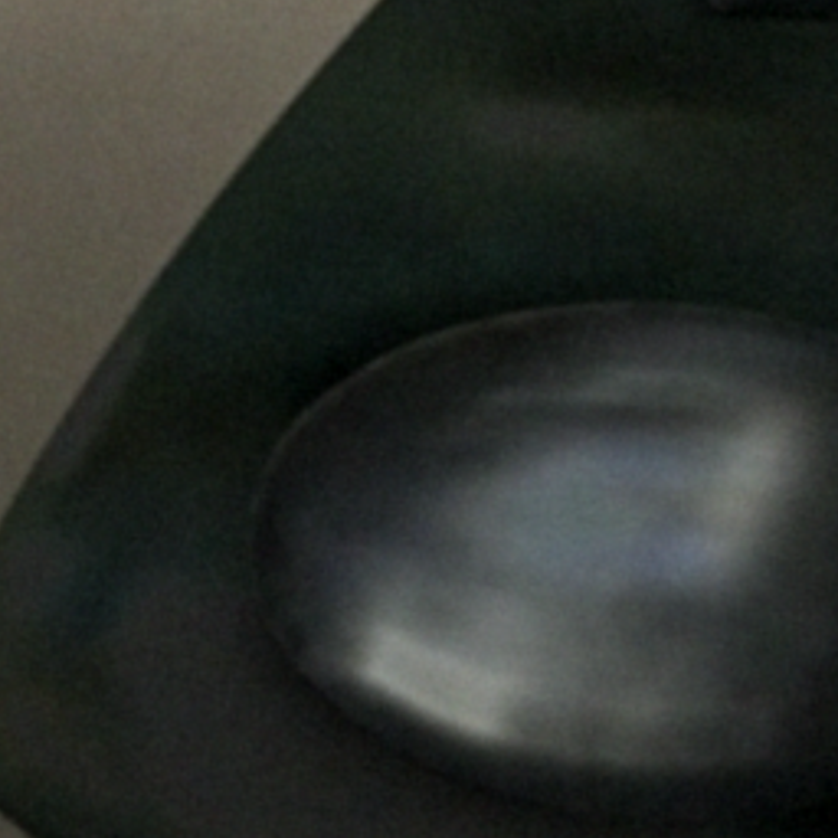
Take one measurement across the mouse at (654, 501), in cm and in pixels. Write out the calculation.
Actual span ≈ 5.2 cm
Endpoints: (654, 304), (654, 818)
Span in the image = 818 − 304 = 514 px
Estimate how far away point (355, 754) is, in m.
0.10
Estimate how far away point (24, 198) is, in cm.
14.8
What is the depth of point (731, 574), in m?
0.07
